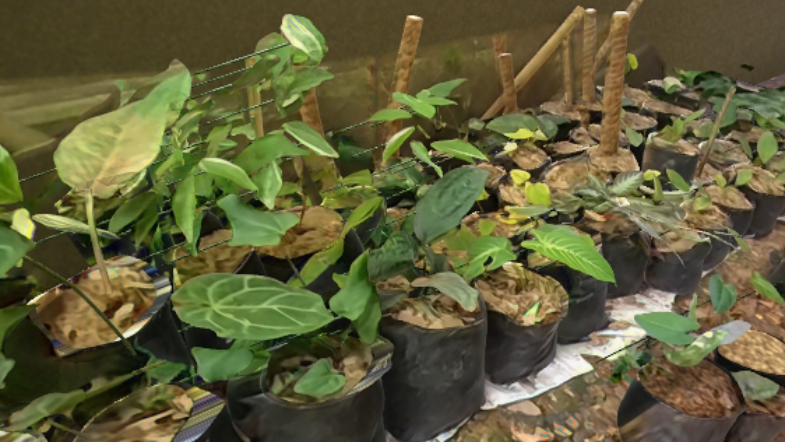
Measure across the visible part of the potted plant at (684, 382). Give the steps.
Physical size ≈ 14.0 cm
Edges: (618, 405), (726, 369)
Size in pixels = √((726 − 618)² + (405 − 369)²) = 114 px
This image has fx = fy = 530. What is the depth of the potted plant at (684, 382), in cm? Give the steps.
Depth = focal length × physical size / size in pixels = 530 × 14.0 / 114 = 65.1 cm
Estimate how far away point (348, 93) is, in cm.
100.3
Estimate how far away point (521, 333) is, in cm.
68.0
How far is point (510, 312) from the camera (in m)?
0.685
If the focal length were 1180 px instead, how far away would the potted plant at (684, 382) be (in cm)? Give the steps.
Depth = focal length × physical size / size in pixels = 1180 × 14.0 / 114 = 144.9 cm
